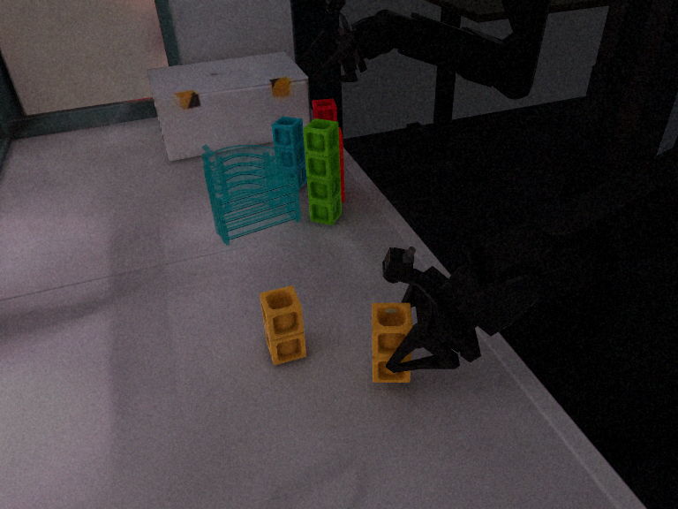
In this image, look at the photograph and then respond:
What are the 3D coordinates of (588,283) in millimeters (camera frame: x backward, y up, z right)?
(-530, -28, 244)

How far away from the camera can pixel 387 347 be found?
0.61 meters

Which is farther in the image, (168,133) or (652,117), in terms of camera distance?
(168,133)

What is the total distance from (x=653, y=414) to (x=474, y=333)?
31.80 inches

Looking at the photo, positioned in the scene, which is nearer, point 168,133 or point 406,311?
point 406,311

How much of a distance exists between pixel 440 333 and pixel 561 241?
0.15m

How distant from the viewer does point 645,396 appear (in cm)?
116.8

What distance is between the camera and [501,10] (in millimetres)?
2015

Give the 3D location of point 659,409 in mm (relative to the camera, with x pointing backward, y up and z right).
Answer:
(-1148, -328, 678)

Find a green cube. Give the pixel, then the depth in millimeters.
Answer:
(321, 130), 861 millimeters

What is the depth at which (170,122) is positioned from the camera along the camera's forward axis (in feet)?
3.76

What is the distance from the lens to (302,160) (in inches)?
41.76

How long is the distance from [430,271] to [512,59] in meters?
0.72

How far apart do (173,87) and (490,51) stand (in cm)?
67.2

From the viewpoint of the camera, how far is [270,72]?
1.23 metres

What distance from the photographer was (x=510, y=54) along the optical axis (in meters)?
1.14

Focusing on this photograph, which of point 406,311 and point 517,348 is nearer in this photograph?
point 406,311

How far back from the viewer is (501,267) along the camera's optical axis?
52.9cm
